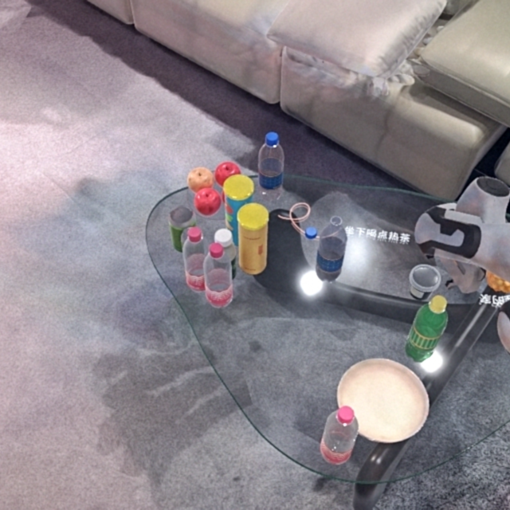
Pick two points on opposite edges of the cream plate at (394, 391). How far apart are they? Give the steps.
Actual span ≈ 19.2 cm
Edge pixels: (357, 363), (410, 436)
Span in the image = √((410 − 357)² + (436 − 363)²) = 90 px
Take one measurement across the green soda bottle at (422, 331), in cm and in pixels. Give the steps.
Actual span ≈ 6.3 cm
Edge pixels: (411, 327), (439, 339)
Span in the image = √((439 − 411)² + (339 − 327)²) = 30 px
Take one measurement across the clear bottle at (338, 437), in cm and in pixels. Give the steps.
Actual span ≈ 6.2 cm
Edge pixels: (323, 432), (354, 443)
Span in the image = √((354 − 323)² + (443 − 432)²) = 33 px
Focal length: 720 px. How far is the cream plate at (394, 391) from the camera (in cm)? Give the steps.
Distance = focal length × actual span ÷ span in the image = 720 × 19.2 ÷ 90 = 153.6 cm
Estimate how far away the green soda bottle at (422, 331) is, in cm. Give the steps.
Distance = focal length × actual span ÷ span in the image = 720 × 6.3 ÷ 30 = 151.2 cm
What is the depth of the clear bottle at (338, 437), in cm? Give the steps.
Distance = focal length × actual span ÷ span in the image = 720 × 6.2 ÷ 33 = 135.3 cm
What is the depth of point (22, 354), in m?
2.121
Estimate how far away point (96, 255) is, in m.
2.305
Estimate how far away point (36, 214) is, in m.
2.412
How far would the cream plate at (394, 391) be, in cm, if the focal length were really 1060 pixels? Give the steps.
Distance = focal length × actual span ÷ span in the image = 1060 × 19.2 ÷ 90 = 226.1 cm
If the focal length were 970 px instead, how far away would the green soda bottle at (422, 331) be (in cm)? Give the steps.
Distance = focal length × actual span ÷ span in the image = 970 × 6.3 ÷ 30 = 203.7 cm
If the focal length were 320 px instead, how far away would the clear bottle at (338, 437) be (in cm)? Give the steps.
Distance = focal length × actual span ÷ span in the image = 320 × 6.2 ÷ 33 = 60.1 cm
